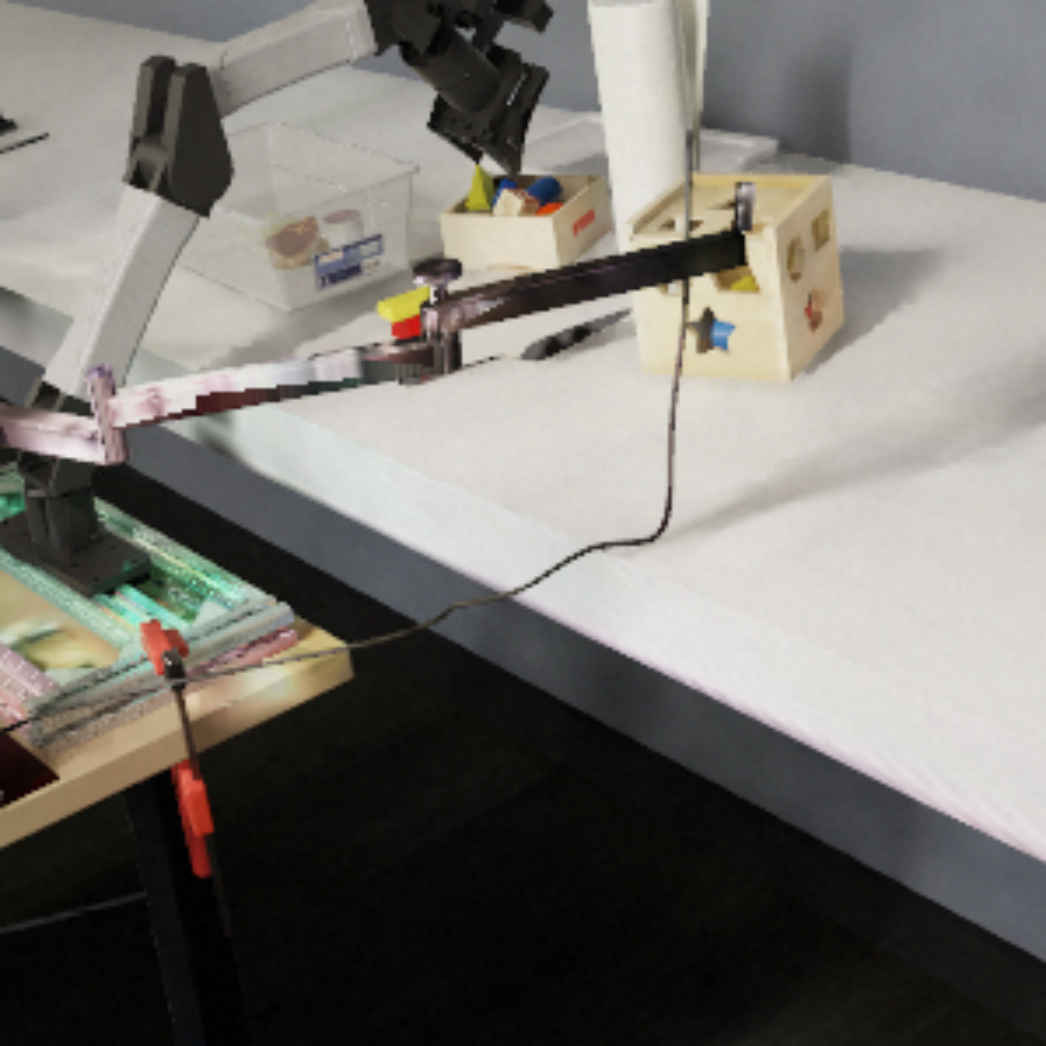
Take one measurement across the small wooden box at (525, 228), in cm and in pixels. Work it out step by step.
Actual size ≈ 18.1 cm
Endpoints: (444, 246), (608, 210)
Size in the image = √((608 - 444)² + (246 - 210)²) = 168 px
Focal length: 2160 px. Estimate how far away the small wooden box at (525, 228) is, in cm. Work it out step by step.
Distance = focal length · actual size / size in the image = 2160 · 18.1 / 168 = 232.7 cm
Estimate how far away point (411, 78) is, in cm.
304.3
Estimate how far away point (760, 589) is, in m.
1.545
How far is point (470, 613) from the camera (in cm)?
340.8
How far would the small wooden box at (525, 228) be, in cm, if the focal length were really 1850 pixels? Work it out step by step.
Distance = focal length · actual size / size in the image = 1850 · 18.1 / 168 = 199.3 cm
